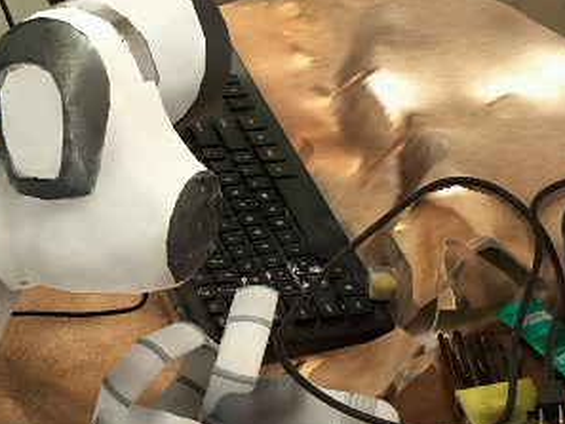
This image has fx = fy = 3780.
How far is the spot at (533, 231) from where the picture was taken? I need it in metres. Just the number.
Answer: 2.61
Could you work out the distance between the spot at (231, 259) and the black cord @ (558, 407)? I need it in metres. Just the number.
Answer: 0.29
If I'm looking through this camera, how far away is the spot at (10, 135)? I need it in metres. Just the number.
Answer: 2.27
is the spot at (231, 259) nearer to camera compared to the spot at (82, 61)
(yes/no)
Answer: No
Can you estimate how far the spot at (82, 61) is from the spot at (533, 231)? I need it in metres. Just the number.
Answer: 0.48
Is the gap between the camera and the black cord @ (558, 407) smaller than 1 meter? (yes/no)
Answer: No
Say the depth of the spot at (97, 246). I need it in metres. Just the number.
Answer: 2.27
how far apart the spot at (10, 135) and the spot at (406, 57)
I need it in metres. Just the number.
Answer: 0.61
